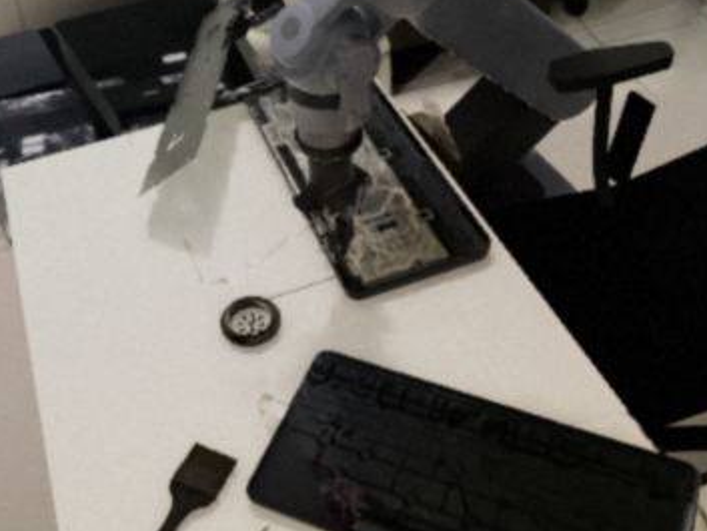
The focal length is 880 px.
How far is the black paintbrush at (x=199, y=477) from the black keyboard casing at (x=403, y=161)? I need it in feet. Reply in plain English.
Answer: Straight line: 1.8 feet.
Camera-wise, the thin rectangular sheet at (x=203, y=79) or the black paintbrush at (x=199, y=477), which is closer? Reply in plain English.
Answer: Should be the black paintbrush.
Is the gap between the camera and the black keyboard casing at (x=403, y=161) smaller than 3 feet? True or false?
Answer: false
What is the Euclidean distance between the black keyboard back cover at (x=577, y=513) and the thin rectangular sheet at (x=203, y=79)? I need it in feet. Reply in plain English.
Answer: It's about 2.5 feet.
